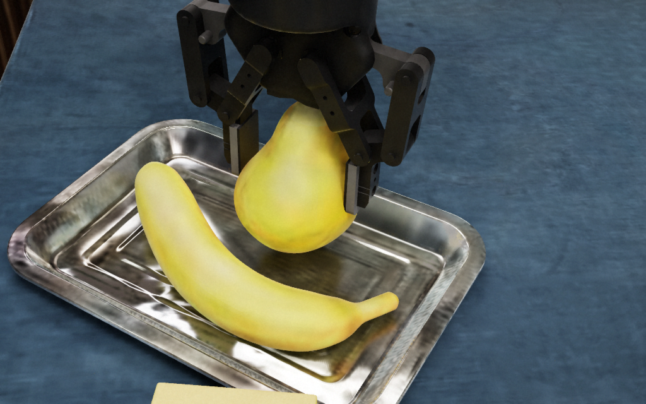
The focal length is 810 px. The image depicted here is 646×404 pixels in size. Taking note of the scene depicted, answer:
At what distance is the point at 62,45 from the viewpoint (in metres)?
0.681

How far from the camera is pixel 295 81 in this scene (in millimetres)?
419

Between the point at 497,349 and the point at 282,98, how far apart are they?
0.280 meters

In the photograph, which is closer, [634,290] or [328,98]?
[328,98]

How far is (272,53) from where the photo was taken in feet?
1.332

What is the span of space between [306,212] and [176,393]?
0.140 meters

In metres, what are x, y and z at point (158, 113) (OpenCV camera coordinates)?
(-0.125, -0.068, 0.616)

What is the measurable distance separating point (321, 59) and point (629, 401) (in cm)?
24.2

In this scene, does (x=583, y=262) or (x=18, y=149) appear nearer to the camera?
(x=583, y=262)

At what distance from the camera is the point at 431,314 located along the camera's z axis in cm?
44.8

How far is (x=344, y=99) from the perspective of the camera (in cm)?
64.1

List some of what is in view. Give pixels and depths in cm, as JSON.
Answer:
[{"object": "yellow banana", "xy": [226, 307], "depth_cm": 43.1}]

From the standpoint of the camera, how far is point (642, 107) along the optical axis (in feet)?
2.123

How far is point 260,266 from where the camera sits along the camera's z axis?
1.617ft

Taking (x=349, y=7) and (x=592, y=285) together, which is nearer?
(x=349, y=7)

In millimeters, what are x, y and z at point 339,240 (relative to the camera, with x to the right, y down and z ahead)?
(11, 25, 514)

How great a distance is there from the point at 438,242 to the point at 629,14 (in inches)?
15.75

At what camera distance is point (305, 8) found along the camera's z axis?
1.192ft
